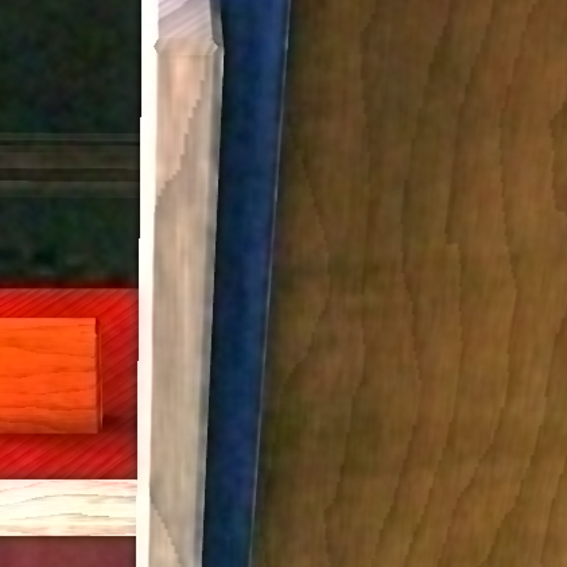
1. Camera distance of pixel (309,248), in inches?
It's 6 inches away.
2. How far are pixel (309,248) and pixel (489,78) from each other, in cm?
Straight line: 3 centimeters.
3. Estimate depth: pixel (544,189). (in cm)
16 centimeters.
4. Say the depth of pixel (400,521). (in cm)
About 19 centimeters from the camera.
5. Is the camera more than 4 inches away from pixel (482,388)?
Yes
